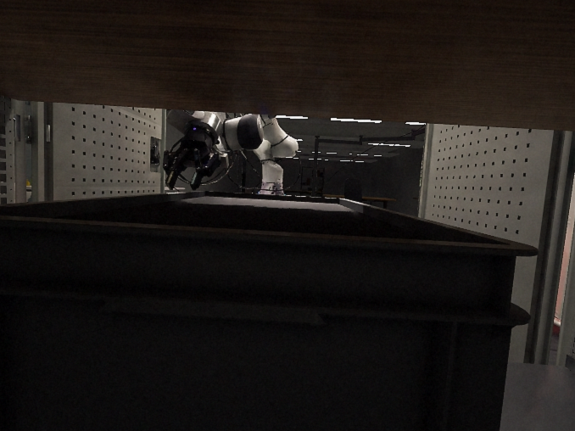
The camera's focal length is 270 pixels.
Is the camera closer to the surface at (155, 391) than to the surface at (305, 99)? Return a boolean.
true
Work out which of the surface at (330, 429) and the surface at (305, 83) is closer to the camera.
the surface at (330, 429)
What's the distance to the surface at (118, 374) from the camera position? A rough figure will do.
19 cm
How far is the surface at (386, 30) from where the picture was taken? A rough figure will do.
25 cm
